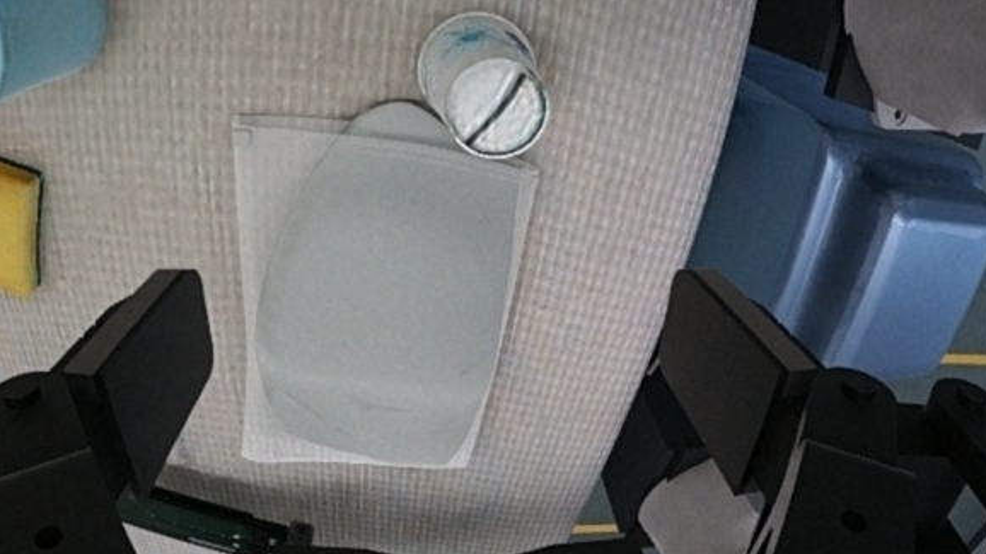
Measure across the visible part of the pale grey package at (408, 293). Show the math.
Actual size ≈ 17.4 cm
Edges: (242, 287), (511, 298)
Size in pixels = sqrt((511 - 242)^2 + (298 - 287)^2) = 269 px
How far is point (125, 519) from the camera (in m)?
0.47
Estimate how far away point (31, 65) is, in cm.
24.2
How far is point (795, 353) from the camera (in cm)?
6.8
